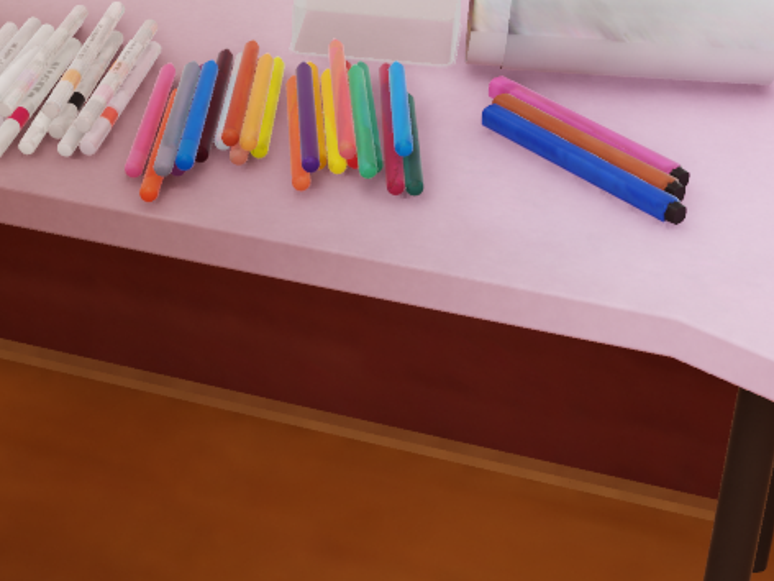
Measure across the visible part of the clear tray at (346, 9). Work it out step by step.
Actual size ~ 9.0 cm
Opposite edges: (293, 9), (460, 23)
Size in pixels = sqrt((460 - 293)**2 + (23 - 9)**2) = 168 px
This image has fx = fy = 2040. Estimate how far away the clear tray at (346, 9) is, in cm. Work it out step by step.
Distance = focal length * actual size / size in pixels = 2040 * 9.0 / 168 = 109.3 cm
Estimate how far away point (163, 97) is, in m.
1.055
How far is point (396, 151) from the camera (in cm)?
100.3
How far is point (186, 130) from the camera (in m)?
1.006
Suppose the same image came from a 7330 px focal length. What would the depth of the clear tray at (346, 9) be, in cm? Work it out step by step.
Distance = focal length * actual size / size in pixels = 7330 * 9.0 / 168 = 392.7 cm
